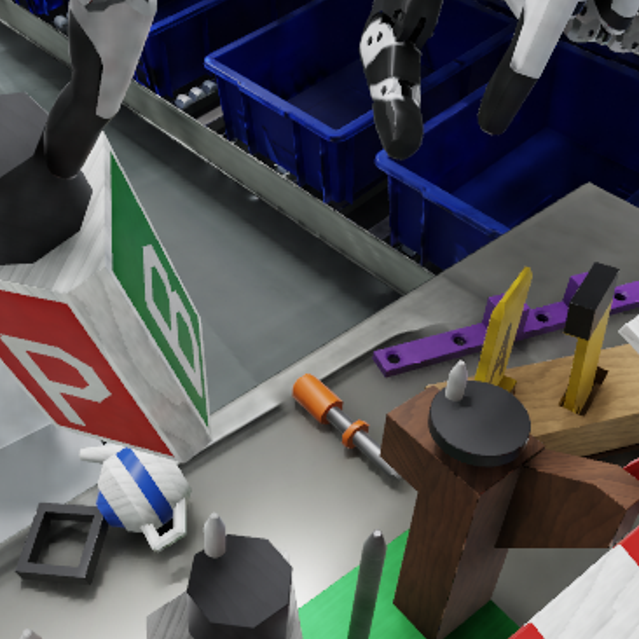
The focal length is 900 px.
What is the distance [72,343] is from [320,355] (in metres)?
0.316

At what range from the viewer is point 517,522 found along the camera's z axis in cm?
32.7

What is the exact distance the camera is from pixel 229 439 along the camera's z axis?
1.507 ft

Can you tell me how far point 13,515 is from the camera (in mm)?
949

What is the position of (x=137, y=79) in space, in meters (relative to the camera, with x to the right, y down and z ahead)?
(-0.377, -0.495, 1.842)

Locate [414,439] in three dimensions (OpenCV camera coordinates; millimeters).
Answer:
(33, 41, 316)

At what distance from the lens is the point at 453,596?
1.133 feet

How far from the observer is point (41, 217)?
18.0 centimetres

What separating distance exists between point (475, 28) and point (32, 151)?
5.423ft

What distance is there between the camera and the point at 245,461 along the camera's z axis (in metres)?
0.449

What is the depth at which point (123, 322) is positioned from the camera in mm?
192

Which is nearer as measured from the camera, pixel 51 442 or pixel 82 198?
pixel 82 198

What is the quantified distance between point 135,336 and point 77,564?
0.239 meters

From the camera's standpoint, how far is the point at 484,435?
0.966 ft

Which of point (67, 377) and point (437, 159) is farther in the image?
point (437, 159)

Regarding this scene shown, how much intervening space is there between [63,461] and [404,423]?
0.764 metres

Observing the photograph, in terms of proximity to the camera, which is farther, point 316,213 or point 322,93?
point 322,93
